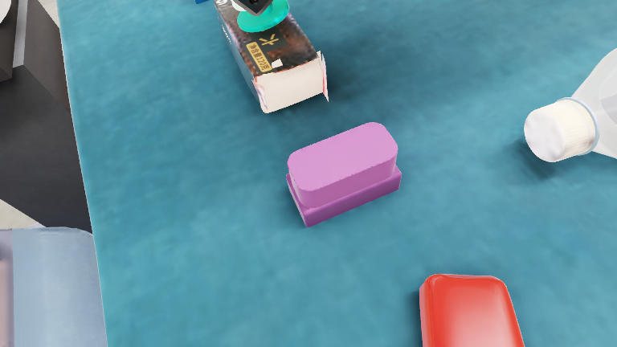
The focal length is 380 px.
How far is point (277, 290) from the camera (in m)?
0.217
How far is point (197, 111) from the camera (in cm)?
29.9
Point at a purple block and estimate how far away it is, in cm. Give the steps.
Pixel: (328, 169)
Opposite edges: (290, 194), (397, 149)
Apparent size = sqrt((397 - 290)^2 + (194 - 149)^2) = 116 px
Actual size: about 6.9 cm
Depth = focal length * actual size / apparent size = 380 * 6.9 / 116 = 22.6 cm
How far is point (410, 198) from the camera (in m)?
0.240
